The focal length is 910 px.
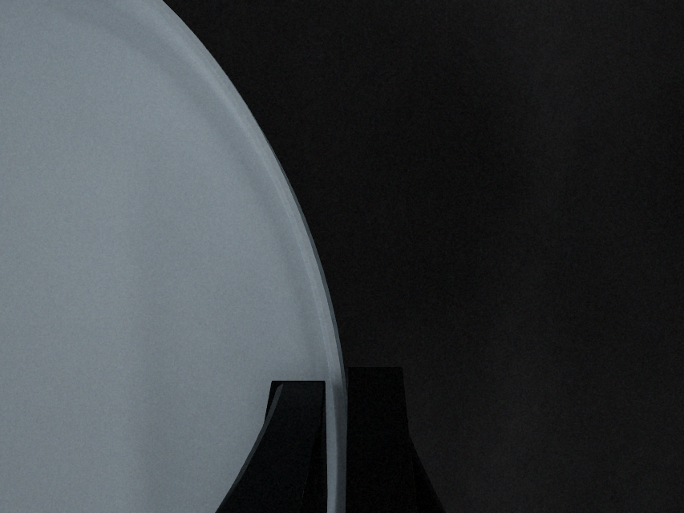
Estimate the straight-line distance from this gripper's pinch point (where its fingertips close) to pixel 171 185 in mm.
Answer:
52

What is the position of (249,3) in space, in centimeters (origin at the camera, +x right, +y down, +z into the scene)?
(-3.0, -8.1, 29.1)

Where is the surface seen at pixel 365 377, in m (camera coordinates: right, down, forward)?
(0.003, 0.018, 0.134)

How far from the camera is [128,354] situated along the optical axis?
7.05 inches

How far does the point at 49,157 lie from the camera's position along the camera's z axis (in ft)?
0.603

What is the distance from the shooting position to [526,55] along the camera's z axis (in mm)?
255

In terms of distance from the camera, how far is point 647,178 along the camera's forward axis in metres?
0.244

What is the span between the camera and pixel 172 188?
172 millimetres

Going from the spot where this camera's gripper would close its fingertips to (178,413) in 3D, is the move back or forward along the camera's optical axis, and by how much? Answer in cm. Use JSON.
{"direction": "forward", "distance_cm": 2.4}

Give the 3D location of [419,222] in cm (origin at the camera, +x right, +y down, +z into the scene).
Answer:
(2.3, -1.0, 27.3)

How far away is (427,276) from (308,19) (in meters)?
0.088

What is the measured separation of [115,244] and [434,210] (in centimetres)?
11.8

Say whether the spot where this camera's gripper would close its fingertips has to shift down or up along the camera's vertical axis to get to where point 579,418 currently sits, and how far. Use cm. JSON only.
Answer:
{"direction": "down", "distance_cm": 2.5}

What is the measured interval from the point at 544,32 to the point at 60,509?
174 millimetres

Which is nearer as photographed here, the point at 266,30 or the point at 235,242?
the point at 235,242

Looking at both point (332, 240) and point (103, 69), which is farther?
point (332, 240)

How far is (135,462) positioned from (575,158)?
145 millimetres

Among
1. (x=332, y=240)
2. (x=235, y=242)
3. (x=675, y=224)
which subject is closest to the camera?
(x=235, y=242)

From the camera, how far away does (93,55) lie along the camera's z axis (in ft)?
0.580

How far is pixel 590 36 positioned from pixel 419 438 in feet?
0.423

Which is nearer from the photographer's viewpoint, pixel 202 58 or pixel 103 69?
pixel 202 58

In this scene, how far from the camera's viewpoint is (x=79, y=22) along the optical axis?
177mm

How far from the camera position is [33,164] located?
0.610ft

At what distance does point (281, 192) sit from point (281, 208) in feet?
0.062

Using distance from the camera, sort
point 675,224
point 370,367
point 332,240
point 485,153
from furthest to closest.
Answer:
1. point 332,240
2. point 485,153
3. point 675,224
4. point 370,367

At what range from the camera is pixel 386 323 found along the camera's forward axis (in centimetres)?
28.1

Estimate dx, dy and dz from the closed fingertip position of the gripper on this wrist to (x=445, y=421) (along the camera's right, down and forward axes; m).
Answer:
(0.032, 0.028, 0.125)
